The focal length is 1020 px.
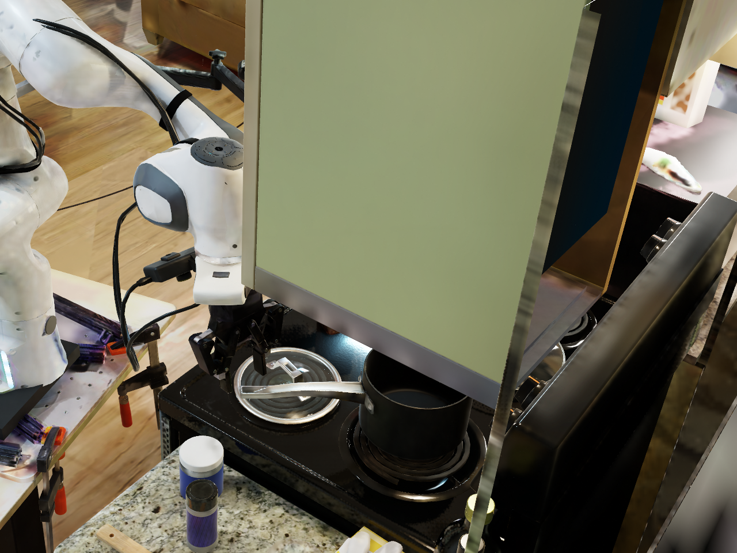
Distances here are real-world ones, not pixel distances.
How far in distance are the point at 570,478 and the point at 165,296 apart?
2.20 m

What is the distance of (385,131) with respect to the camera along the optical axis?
2.779 ft

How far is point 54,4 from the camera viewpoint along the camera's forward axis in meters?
1.35

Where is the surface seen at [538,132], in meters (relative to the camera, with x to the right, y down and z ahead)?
(0.127, -0.108, 0.765)

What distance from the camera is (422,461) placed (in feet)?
5.16

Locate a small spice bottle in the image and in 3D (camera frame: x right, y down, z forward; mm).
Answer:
(200,525), at (-237, 349, 1439)

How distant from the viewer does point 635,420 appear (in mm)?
1666

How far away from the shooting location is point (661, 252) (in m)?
1.60

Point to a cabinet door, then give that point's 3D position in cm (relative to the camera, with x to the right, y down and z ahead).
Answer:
[247,263], at (-12.0, -1.3, 102.0)

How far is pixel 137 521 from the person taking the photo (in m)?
1.51

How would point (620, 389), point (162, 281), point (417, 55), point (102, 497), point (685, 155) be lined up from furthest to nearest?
point (102, 497), point (685, 155), point (620, 389), point (162, 281), point (417, 55)

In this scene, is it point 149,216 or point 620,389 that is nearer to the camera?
point 149,216

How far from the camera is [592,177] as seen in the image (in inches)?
35.74

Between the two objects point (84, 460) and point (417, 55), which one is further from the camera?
point (84, 460)

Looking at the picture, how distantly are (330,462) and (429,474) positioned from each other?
0.15 metres

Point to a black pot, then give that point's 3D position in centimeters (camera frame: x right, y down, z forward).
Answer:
[424,409], at (8.2, 19.5, 150.0)

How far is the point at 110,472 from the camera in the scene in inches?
106.76

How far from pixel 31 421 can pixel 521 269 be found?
1.21 m

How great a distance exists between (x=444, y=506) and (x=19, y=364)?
2.590ft

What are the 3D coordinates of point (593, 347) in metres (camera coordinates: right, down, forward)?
(0.305, 0.096, 1.389)
